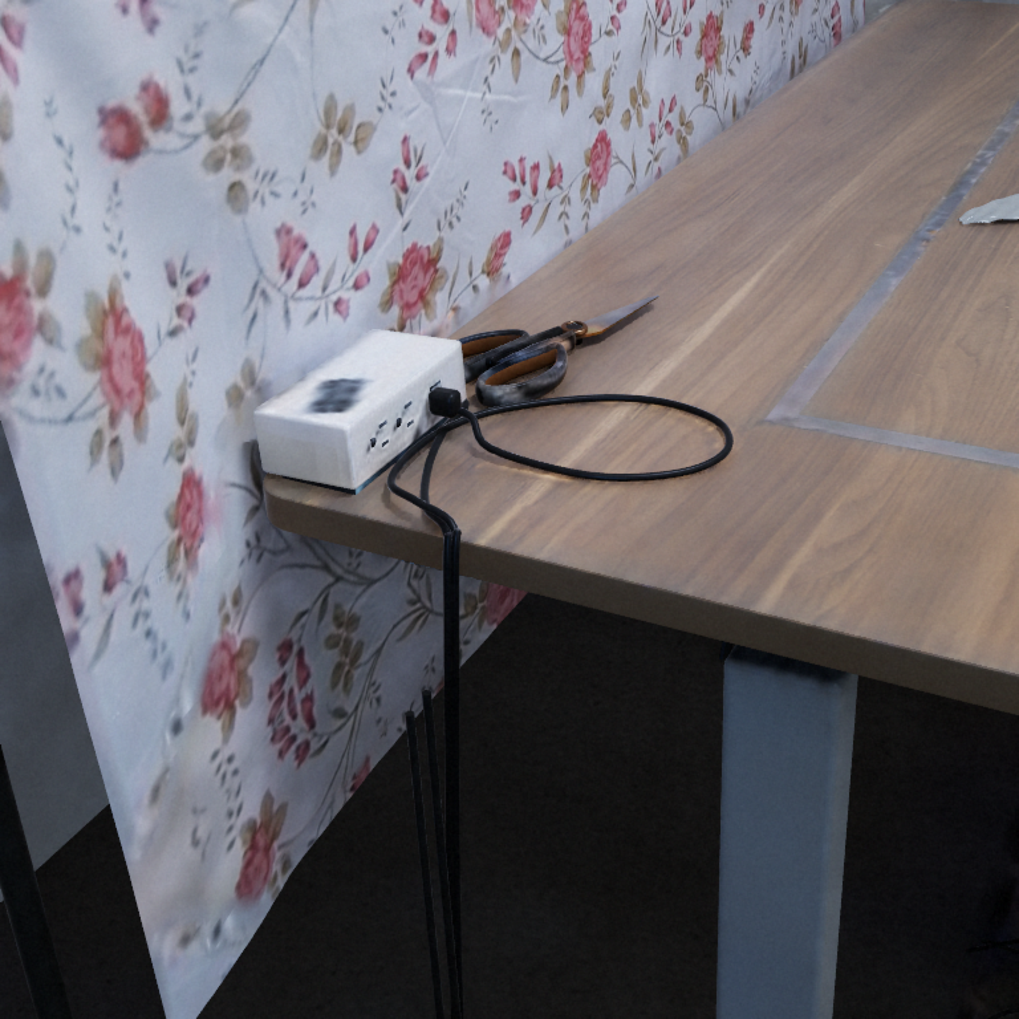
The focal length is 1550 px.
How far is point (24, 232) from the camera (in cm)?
72.7
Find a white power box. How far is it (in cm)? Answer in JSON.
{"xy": [369, 406], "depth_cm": 94.7}
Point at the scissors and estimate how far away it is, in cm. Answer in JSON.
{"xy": [502, 356], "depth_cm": 108.6}
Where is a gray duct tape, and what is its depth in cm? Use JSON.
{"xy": [1001, 208], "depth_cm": 131.7}
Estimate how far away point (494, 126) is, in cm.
116.2
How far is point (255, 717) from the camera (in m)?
1.018
